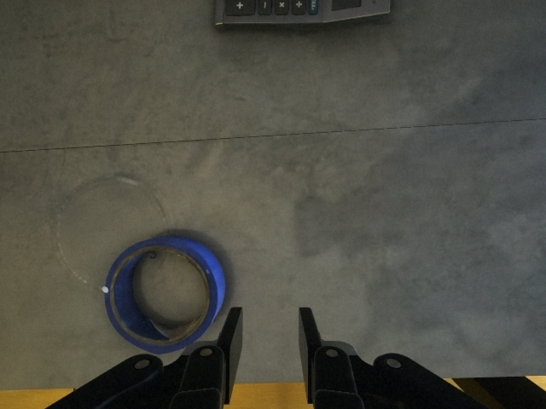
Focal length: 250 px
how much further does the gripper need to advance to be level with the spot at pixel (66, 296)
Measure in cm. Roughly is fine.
~10 cm
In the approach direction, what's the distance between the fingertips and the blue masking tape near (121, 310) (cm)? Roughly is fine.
~8 cm
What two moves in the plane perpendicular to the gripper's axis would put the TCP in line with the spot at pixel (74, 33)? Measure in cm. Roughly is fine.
left: 18 cm, up: 22 cm
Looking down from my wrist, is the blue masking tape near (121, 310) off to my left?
yes
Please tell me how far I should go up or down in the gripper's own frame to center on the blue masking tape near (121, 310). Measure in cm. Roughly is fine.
down: 3 cm
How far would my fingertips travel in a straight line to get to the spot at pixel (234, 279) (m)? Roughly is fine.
~0.10 m
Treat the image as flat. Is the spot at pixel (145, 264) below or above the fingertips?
above
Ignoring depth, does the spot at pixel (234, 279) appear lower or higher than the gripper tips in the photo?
higher
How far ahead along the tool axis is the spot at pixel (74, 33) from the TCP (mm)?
~97 mm
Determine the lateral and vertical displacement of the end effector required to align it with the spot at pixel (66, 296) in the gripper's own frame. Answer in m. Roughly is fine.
left: 0.19 m, down: 0.02 m
